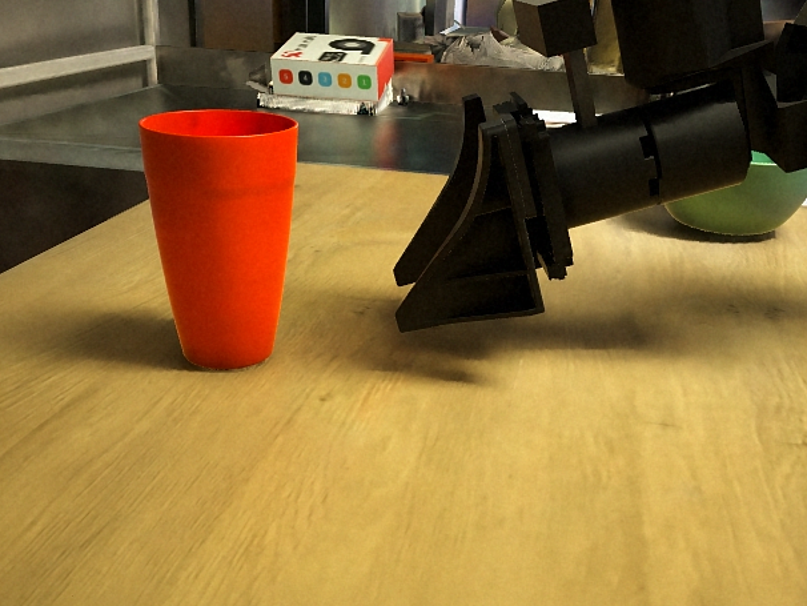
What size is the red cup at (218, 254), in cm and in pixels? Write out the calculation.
Physical size ≈ 14.6 cm
Endpoints: (218, 109), (218, 368)
Apparent size = 368 - 109 = 259 px
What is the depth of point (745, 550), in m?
0.37
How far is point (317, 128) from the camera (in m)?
1.24
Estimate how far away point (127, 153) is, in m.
1.06
